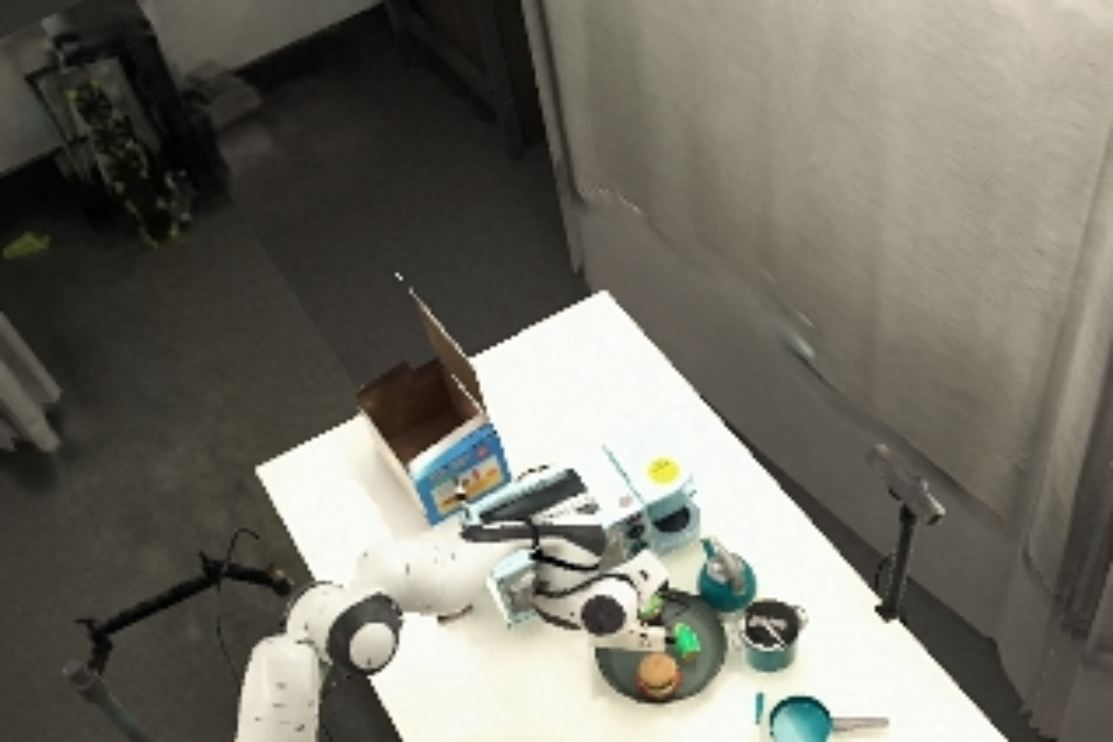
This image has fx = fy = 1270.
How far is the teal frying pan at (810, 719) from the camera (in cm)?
223.1
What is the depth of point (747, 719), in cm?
231.6
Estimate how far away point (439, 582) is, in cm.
188.0
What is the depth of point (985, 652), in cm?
319.3
